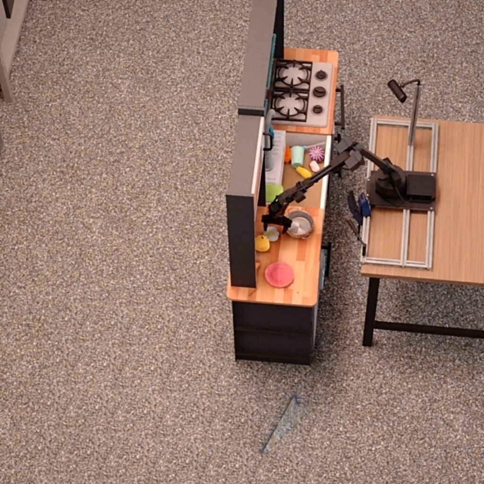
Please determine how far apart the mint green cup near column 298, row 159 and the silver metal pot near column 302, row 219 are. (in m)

Roughly 0.29m in a straight line.

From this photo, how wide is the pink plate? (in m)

0.10m wide.

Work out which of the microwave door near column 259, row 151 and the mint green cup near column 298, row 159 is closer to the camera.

That would be the microwave door.

